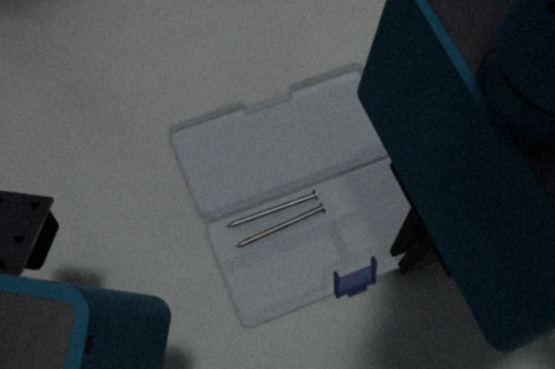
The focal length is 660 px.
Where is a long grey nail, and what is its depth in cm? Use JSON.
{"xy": [254, 217], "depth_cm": 39.0}
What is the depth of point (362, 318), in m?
0.373
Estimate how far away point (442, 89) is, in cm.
23.9
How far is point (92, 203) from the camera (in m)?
0.400
